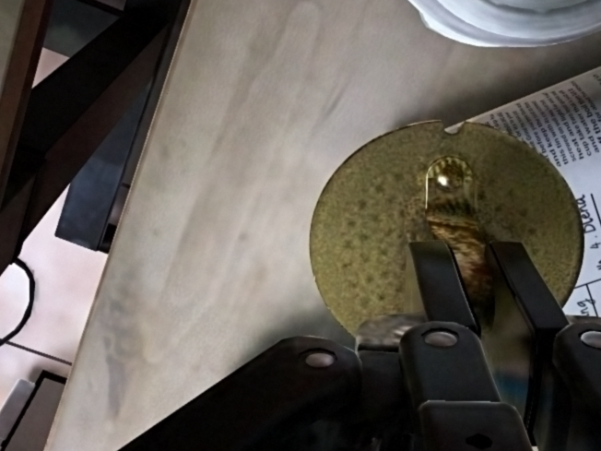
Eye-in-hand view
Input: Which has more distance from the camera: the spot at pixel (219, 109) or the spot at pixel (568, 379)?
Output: Looks like the spot at pixel (219, 109).
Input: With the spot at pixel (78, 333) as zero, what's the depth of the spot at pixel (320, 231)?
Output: -1.242 metres.
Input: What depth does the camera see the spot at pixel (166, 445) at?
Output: Roughly 0.100 metres.
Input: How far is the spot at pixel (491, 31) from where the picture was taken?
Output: 0.232 metres or so.
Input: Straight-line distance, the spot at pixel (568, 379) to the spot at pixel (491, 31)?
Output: Looks like 0.136 metres.
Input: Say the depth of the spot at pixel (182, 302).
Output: About 0.350 metres from the camera.
